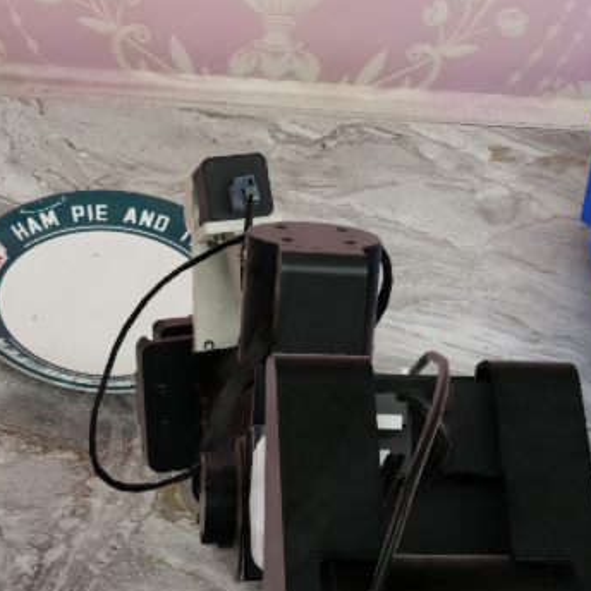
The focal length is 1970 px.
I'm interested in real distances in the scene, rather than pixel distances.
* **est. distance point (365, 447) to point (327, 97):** 86 cm
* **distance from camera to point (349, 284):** 81 cm
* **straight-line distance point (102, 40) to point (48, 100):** 6 cm
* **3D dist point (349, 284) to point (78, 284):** 43 cm
